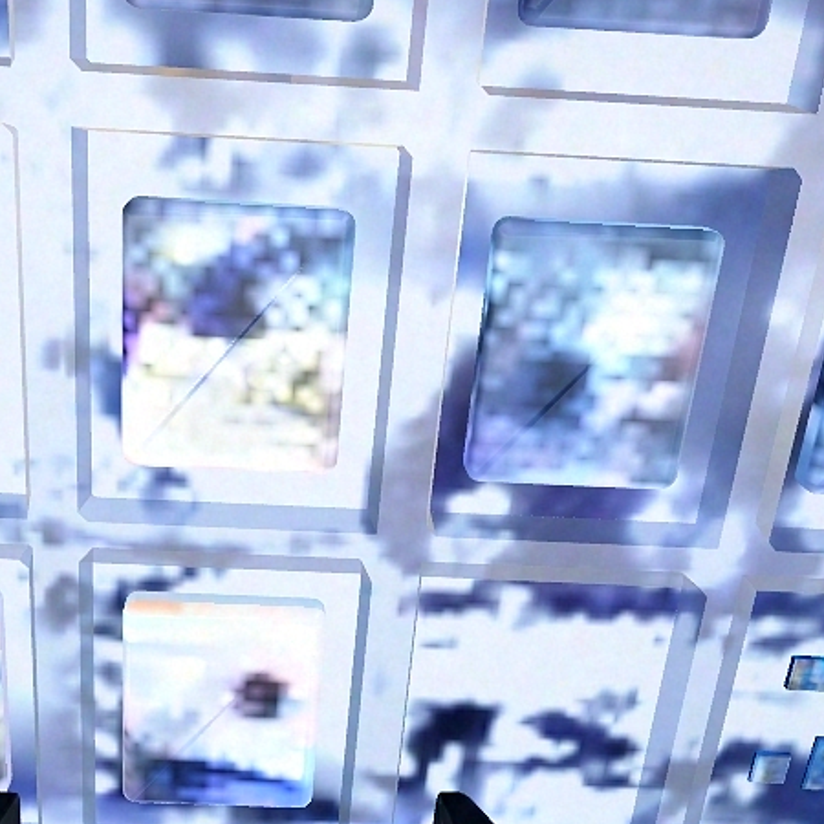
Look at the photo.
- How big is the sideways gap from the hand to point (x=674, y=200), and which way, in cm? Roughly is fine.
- Roughly 5 centimeters right.
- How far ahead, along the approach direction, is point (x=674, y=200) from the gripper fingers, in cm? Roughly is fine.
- 3 centimeters in the pointing direction.
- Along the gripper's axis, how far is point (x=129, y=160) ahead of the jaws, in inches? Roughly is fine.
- Roughly 1 inch ahead of the tips.
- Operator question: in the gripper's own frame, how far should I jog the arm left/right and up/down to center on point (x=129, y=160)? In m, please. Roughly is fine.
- The gripper should go 0.01 meters left and 0.07 meters up.
